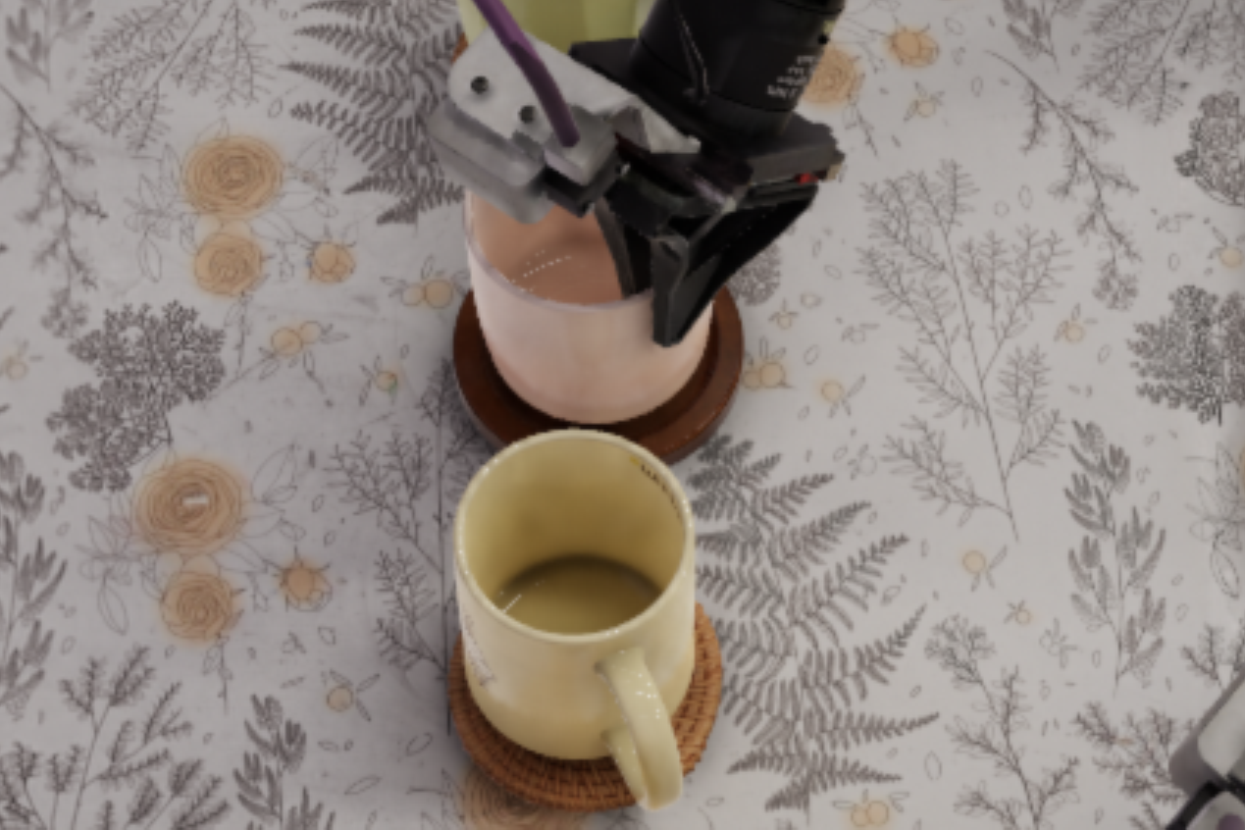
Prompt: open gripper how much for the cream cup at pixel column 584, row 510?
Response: For the cream cup at pixel column 584, row 510, the width is 80 mm.

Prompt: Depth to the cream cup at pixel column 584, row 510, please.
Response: From the lens, the cream cup at pixel column 584, row 510 is about 1116 mm away.

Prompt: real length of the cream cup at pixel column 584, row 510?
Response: The longest side of the cream cup at pixel column 584, row 510 is approximately 120 mm.

